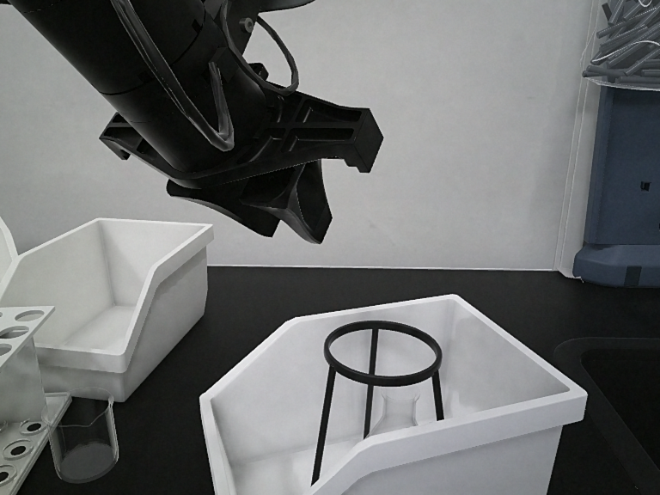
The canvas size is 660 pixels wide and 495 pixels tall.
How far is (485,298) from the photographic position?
74.2cm

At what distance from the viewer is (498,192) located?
80.2cm

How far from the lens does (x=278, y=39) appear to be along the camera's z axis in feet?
0.876

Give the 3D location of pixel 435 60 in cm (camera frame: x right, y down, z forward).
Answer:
(14.3, -25.5, 74.5)

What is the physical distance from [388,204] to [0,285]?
50.6cm

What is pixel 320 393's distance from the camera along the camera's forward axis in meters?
0.445

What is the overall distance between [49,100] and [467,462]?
0.747 metres

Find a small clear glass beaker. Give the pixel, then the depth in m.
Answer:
(93, 430), 0.410 m

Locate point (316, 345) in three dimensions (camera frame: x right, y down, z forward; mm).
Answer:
(-11, 78, 434)

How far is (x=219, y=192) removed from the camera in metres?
0.299

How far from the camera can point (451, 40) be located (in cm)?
73.6

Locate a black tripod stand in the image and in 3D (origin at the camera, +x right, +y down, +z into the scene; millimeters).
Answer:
(345, 371), at (9, 78, 342)

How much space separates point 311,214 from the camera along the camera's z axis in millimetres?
306

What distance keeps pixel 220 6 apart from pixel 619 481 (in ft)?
1.430

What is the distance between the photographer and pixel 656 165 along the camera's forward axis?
739mm

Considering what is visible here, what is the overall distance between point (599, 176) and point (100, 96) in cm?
70.2

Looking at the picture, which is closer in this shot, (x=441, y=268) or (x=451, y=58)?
(x=451, y=58)

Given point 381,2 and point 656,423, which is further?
point 381,2

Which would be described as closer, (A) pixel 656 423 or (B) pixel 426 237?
(A) pixel 656 423
